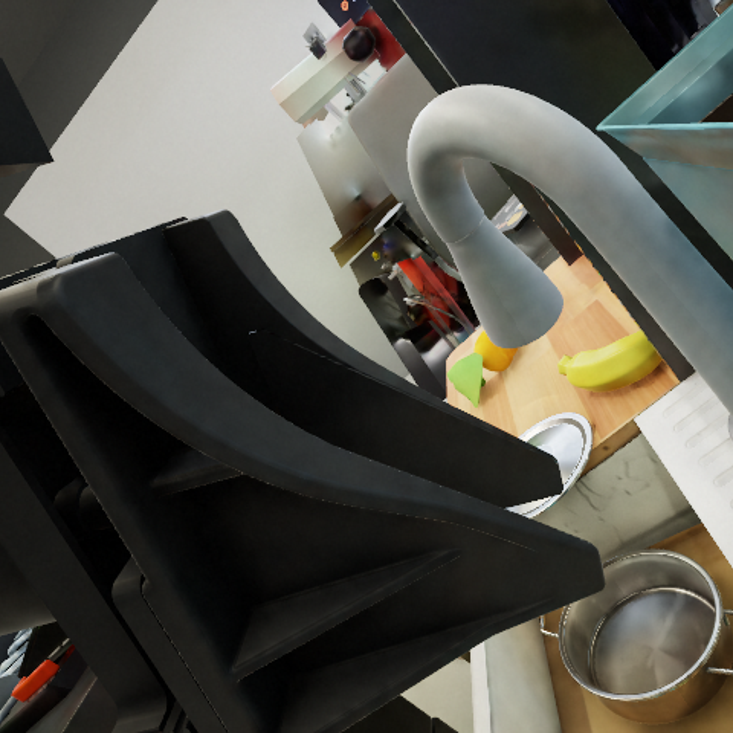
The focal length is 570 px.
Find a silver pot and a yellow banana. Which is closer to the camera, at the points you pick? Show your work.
Silver pot: pixel (663, 648), depth: about 34.0 cm
Yellow banana: pixel (620, 371), depth: about 38.8 cm
Comparison: 34.0 < 38.8
Closer: silver pot
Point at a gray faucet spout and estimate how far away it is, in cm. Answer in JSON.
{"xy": [658, 258], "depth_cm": 15.6}
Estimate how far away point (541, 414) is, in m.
0.46
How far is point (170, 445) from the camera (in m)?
0.10
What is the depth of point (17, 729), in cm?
34.4
